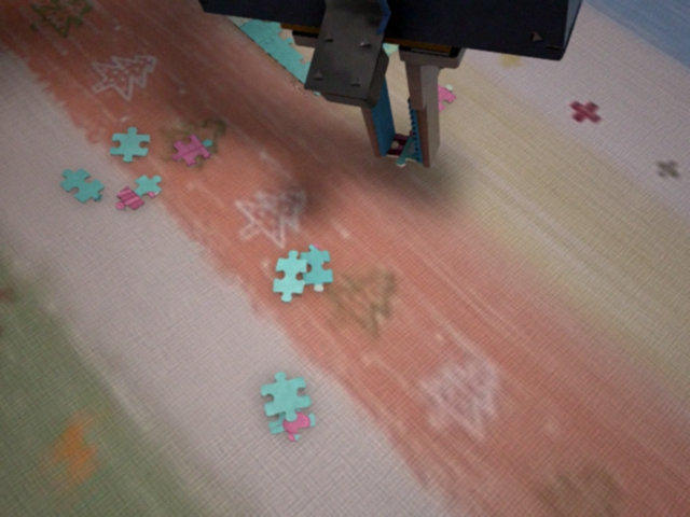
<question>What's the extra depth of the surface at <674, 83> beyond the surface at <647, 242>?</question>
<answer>70 mm</answer>
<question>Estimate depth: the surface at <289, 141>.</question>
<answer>417 mm</answer>
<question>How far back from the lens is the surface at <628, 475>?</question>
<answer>322 mm</answer>
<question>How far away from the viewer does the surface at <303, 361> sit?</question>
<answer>343 mm</answer>
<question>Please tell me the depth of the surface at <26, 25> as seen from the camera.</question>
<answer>456 mm</answer>
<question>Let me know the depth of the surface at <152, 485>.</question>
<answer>308 mm</answer>
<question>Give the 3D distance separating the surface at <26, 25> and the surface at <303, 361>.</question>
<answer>294 mm</answer>
